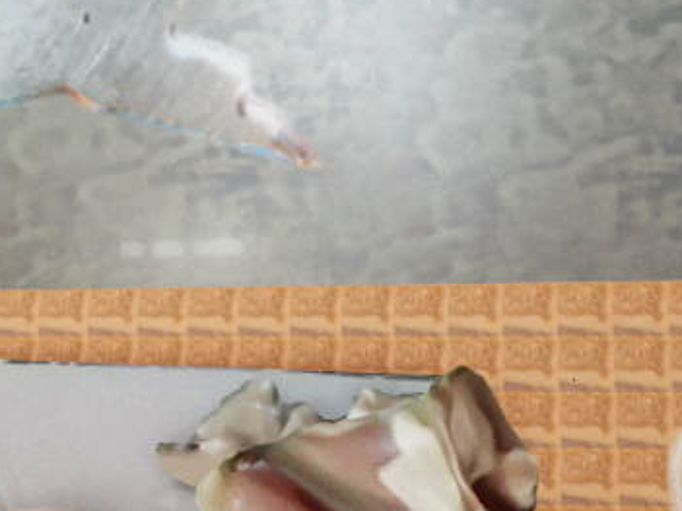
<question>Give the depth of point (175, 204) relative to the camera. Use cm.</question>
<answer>roughly 25.2 cm</answer>
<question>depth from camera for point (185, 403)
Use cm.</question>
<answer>roughly 22.1 cm</answer>
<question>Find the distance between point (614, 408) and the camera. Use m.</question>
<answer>roughly 0.207 m</answer>
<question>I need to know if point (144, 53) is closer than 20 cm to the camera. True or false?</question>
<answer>false</answer>
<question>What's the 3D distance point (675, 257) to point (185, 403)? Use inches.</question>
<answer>roughly 7.8 in</answer>
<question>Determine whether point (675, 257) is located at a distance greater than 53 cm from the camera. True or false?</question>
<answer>false</answer>
